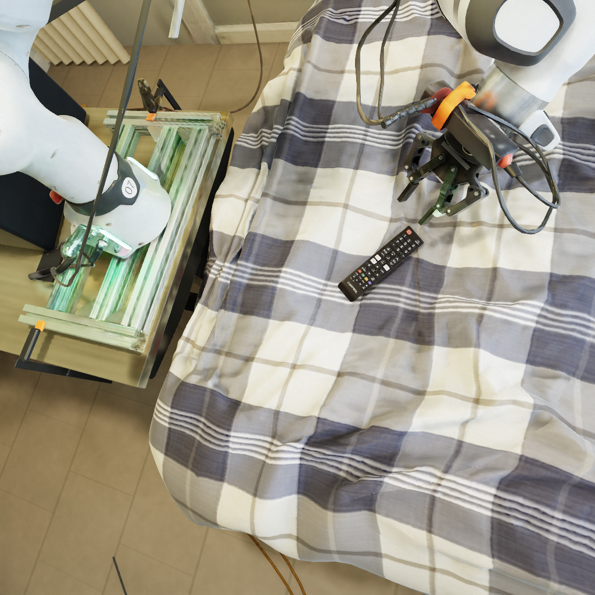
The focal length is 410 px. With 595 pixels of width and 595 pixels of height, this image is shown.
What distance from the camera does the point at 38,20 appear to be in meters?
0.45

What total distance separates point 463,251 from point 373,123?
1.035 feet

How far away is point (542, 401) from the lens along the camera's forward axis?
578mm

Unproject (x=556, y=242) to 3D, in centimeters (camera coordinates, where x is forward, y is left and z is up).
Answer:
(65.4, -41.1, 8.8)

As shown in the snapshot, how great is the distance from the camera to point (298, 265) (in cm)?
75.9

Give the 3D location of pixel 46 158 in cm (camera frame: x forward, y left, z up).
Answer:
(55.2, 33.6, 18.6)

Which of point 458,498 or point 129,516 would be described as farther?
point 129,516

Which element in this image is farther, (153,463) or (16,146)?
(153,463)

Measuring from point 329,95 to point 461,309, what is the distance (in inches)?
20.44

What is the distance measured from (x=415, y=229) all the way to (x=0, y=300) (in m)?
0.88

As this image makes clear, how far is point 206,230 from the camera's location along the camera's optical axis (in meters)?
0.92

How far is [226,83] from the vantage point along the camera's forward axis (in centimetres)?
192.2

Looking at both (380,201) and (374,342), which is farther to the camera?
(380,201)

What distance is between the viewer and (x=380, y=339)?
71.6cm

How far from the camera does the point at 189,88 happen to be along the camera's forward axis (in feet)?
6.49

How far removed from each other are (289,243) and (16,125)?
0.45m

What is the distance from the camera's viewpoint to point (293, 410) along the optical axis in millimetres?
684

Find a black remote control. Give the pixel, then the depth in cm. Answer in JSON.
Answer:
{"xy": [358, 287], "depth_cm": 73.5}
